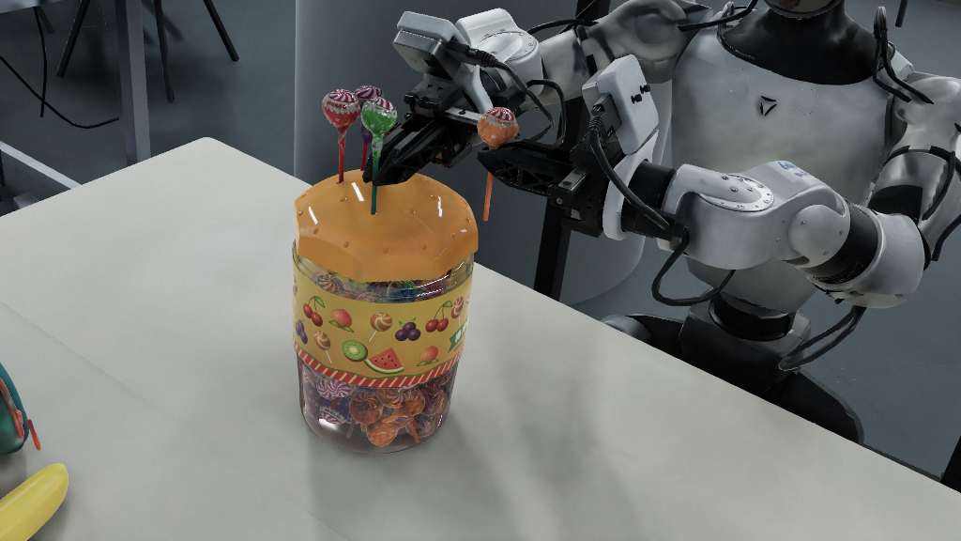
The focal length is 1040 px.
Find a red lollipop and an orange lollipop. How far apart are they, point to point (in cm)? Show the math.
Red lollipop: at (347, 104), depth ≈ 78.2 cm
Orange lollipop: at (494, 129), depth ≈ 72.6 cm
Offset across the image ≈ 11.3 cm
Depth offset = 78.2 − 72.6 = 5.6 cm
Straight-line distance = √(offset across the image² + depth offset²) = √(11.3² + 5.6²) = 12.6 cm
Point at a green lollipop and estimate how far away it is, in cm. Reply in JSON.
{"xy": [373, 112], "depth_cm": 75.4}
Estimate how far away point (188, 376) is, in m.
0.953
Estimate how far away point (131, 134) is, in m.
2.438
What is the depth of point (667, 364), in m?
1.049
